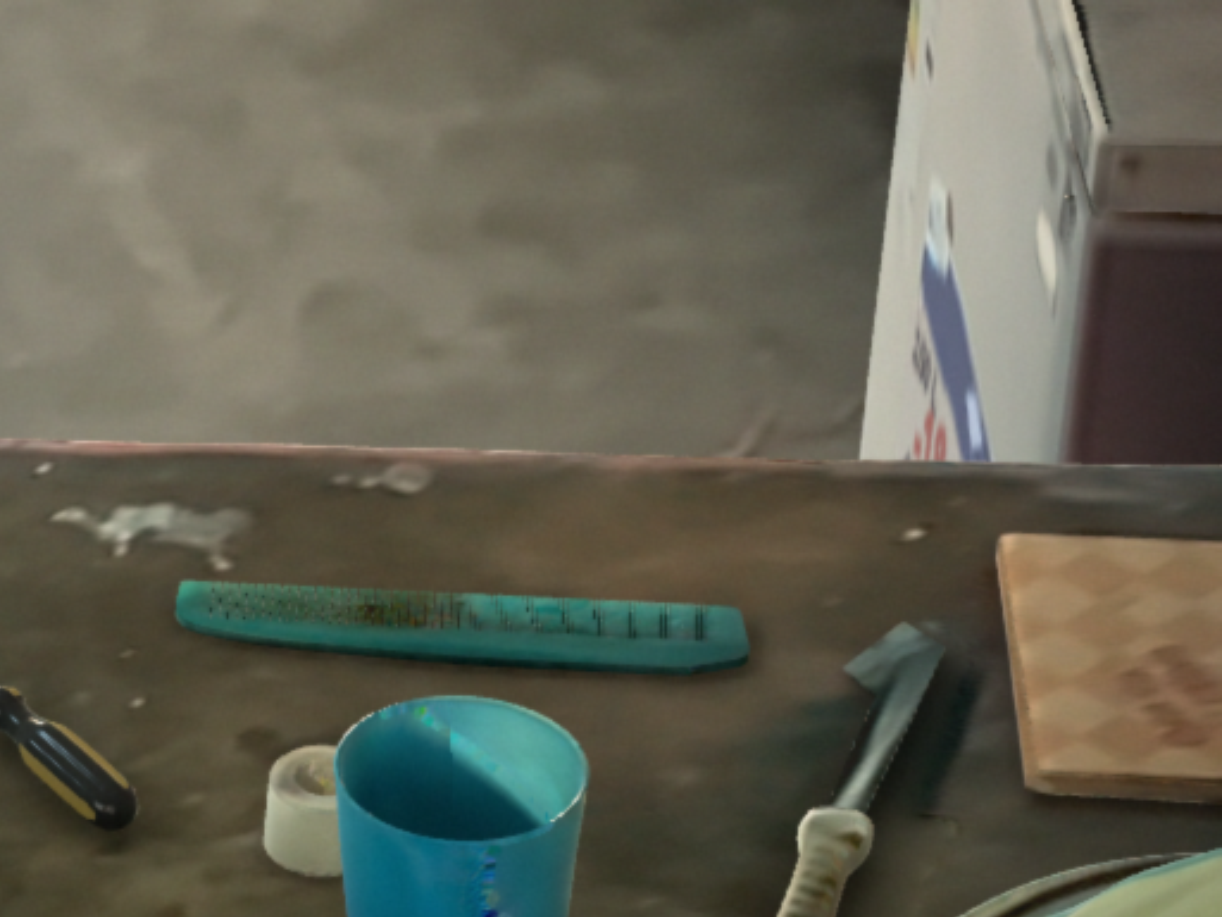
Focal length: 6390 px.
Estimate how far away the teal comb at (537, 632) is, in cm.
223.4
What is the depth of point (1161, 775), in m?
2.165
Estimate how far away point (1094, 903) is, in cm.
202.8
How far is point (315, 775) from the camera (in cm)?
213.3
